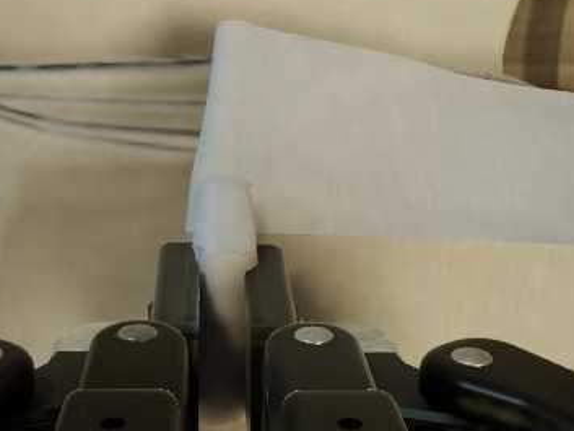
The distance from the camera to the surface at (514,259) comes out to 20.6 centimetres.
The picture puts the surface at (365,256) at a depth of 20.0 centimetres.
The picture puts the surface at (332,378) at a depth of 13.6 centimetres.
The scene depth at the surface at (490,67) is 27.8 centimetres.
